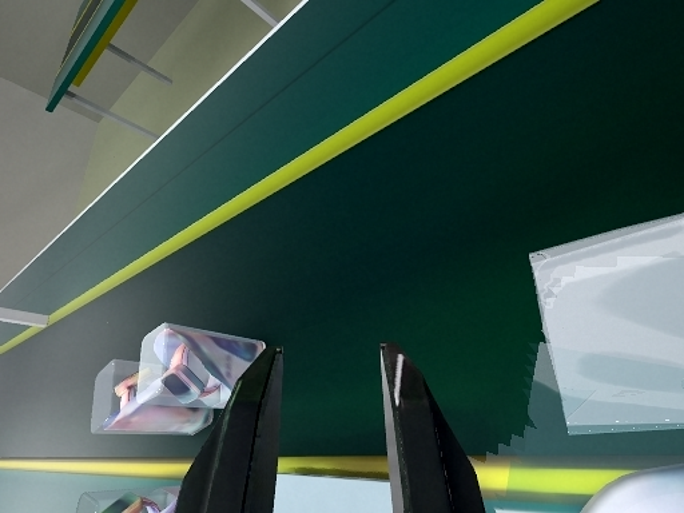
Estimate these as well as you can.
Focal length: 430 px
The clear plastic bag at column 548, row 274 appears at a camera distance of 12.2 inches.
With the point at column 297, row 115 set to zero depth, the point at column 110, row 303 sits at 12.4 inches.
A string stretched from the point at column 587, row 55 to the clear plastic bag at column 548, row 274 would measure 7.3 inches.
